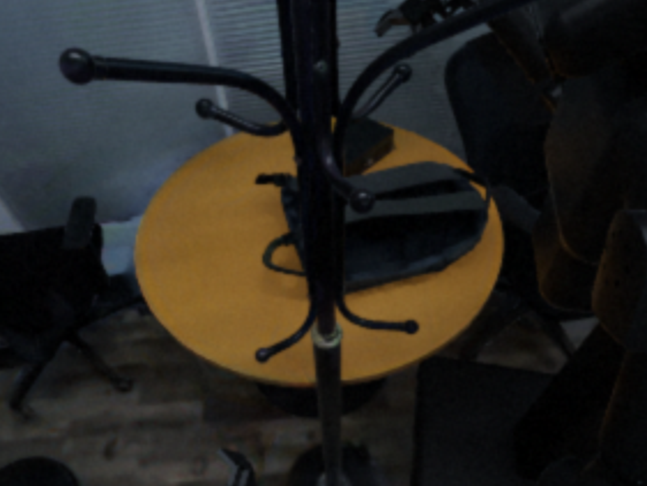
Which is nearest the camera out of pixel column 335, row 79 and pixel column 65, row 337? pixel column 335, row 79
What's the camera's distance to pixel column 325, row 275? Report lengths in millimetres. 628
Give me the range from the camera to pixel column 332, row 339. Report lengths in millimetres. 743
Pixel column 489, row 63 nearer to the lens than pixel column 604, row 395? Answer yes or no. No
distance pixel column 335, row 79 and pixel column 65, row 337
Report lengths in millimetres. 1725
